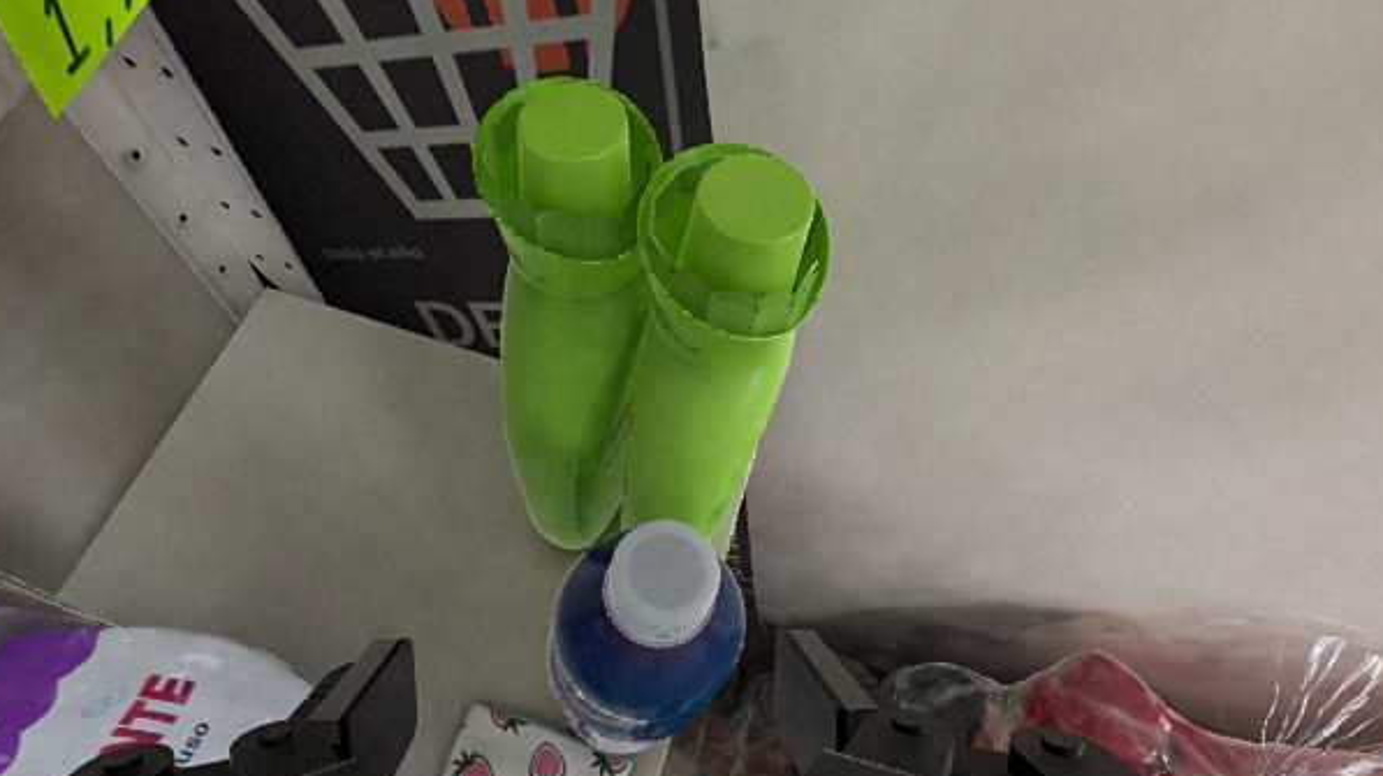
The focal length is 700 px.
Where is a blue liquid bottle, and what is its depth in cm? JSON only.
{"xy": [626, 684], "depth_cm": 21.9}
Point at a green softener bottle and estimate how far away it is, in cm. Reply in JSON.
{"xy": [689, 450], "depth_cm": 27.4}
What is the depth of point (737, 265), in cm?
21.3
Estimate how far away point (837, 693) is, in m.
0.114
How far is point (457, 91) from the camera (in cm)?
37.6
